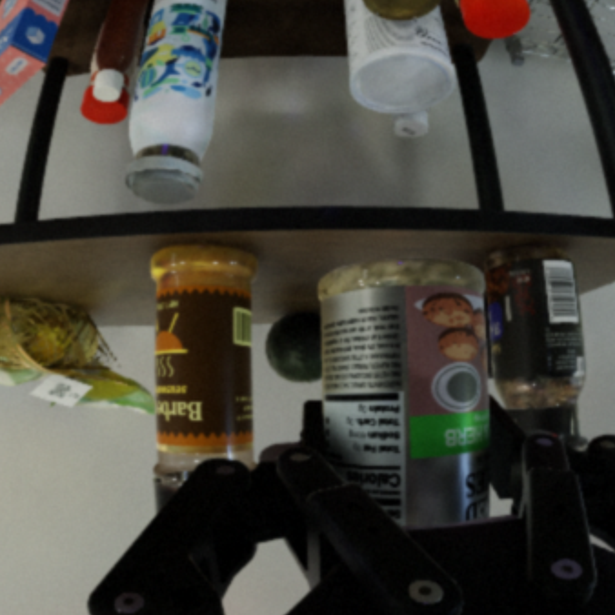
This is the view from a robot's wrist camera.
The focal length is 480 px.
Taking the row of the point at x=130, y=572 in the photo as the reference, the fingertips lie above it.
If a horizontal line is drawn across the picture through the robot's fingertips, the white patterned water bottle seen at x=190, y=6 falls above it.
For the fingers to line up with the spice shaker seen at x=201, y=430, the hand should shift 3.2 inches to the left.
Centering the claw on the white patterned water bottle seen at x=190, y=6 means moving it 5.8 inches to the left and 10.9 inches up.
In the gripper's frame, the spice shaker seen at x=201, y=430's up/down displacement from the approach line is 0.9 inches down.
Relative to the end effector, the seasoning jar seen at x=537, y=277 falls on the right.
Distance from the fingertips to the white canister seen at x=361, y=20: 15.3 inches.
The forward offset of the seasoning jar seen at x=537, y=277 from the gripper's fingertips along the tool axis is 2.6 inches.
